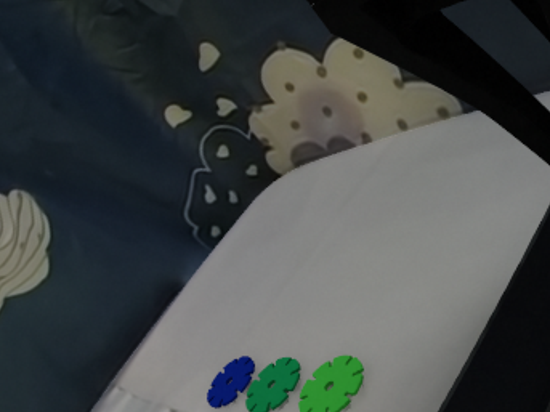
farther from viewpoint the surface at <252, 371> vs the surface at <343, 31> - The surface at <252, 371>
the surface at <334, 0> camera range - 114 mm
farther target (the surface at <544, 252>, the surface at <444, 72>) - The surface at <544, 252>
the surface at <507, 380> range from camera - 135 mm
